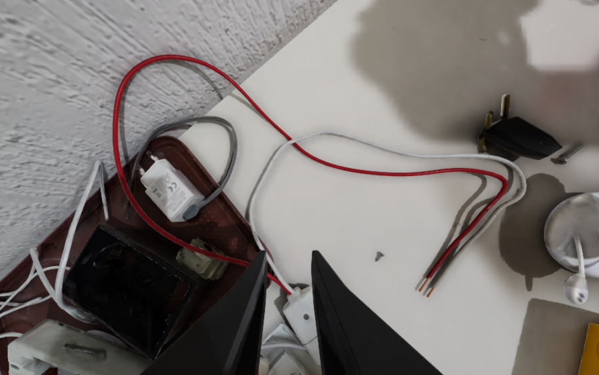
Would you say the black box at [120, 307] lies more than 8.8 centimetres from where the camera is? Return JSON. Answer: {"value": true}
Find the distance between the black plug at [506, 136] and the camera. Answer in cm. Return JSON. Answer: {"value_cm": 17.8}
How far from the camera would you say the white wire at [520, 177] is (cm)? Return JSON. Answer: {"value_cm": 18.3}
I'd like to know the distance between pixel [398, 36] and the white wire at [520, 177]. Answer in cm. Return JSON. Answer: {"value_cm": 16.1}
